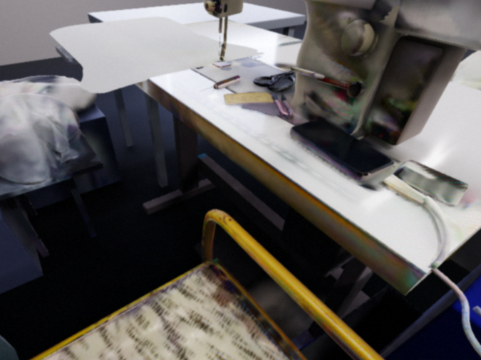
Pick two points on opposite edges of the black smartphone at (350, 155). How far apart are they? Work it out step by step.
Actual size ≈ 14.0 cm
Edge pixels: (297, 125), (381, 173)
Size in the image = √((381 - 297)² + (173 - 125)²) = 97 px
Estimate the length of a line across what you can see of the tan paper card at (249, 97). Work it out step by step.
Actual size ≈ 9.3 cm
Edge pixels: (224, 99), (272, 97)
Size in the image = √((272 - 224)² + (99 - 97)²) = 48 px
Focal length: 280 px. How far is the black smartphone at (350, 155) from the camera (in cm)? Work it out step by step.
Distance from the camera = focal length · actual size / size in the image = 280 · 14.0 / 97 = 40.4 cm
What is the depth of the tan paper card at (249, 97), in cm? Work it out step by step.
Distance from the camera = focal length · actual size / size in the image = 280 · 9.3 / 48 = 54.2 cm
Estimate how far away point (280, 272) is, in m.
0.355
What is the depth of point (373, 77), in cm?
37.7
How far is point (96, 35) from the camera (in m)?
0.854
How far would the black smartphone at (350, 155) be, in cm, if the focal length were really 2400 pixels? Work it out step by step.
Distance from the camera = focal length · actual size / size in the image = 2400 · 14.0 / 97 = 346.4 cm
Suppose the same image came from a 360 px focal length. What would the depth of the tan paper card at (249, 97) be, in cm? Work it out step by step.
Distance from the camera = focal length · actual size / size in the image = 360 · 9.3 / 48 = 69.8 cm
